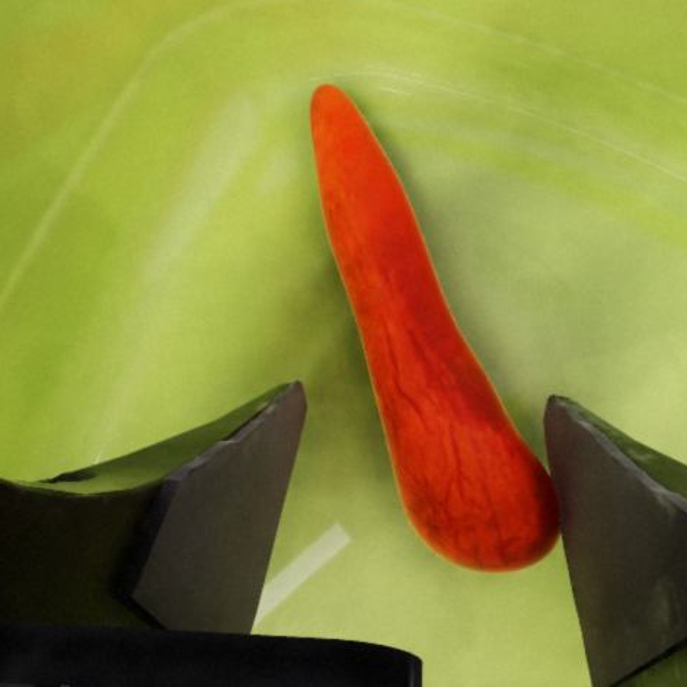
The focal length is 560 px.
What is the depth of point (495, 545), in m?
0.131
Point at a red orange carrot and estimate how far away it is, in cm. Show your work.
Pixel: (437, 403)
Opposite edges: (315, 175), (516, 571)
Size in the image = √((516 − 315)² + (571 − 175)²) = 444 px
Physical size ≈ 11.5 cm
Distance from the camera = focal length × physical size / size in the image = 560 × 11.5 / 444 = 14.5 cm
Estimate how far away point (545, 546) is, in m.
0.134
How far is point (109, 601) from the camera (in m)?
0.068
